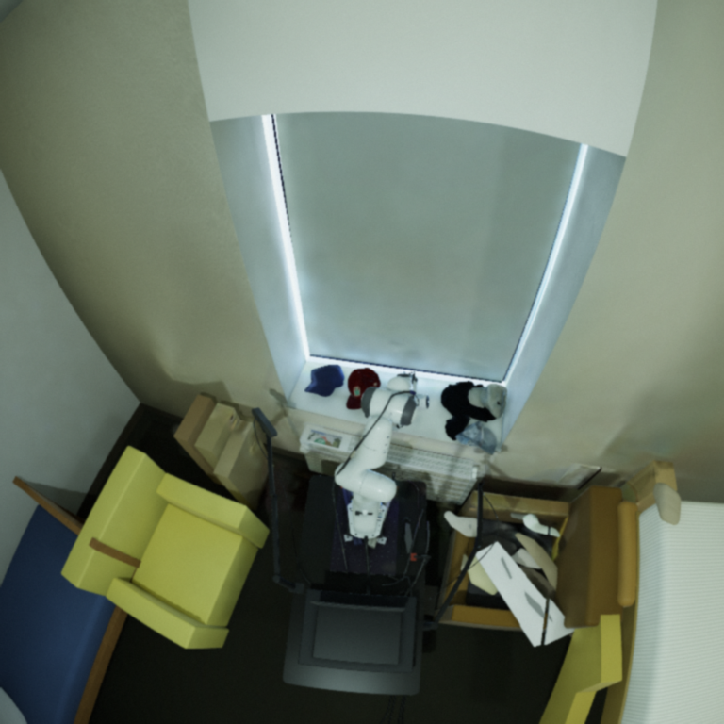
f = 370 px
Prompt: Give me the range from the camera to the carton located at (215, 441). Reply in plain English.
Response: 2.08 m from the camera.

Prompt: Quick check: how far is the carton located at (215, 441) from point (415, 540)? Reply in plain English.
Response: Around 1.27 m.

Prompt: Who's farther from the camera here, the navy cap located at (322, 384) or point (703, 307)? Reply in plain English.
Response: It's the navy cap located at (322, 384).

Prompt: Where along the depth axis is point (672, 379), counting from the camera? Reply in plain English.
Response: 1.18 m.

